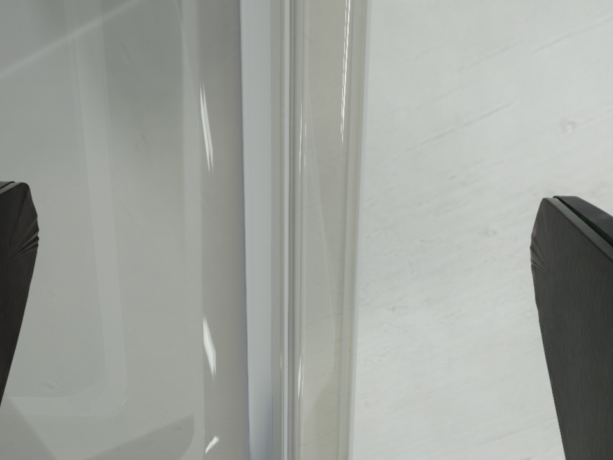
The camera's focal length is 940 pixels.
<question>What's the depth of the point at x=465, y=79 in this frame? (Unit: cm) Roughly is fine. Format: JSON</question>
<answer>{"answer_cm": 24}</answer>
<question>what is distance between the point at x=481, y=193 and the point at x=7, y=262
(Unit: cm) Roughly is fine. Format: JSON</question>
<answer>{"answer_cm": 14}</answer>
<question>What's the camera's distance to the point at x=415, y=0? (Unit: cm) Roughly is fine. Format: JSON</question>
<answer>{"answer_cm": 23}</answer>
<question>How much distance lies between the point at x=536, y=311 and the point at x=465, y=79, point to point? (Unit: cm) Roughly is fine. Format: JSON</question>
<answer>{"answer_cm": 7}</answer>
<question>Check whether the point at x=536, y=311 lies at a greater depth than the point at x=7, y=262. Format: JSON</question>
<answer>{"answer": true}</answer>
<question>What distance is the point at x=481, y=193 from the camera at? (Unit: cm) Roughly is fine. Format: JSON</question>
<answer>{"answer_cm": 25}</answer>
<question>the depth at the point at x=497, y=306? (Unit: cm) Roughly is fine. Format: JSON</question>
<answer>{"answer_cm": 27}</answer>
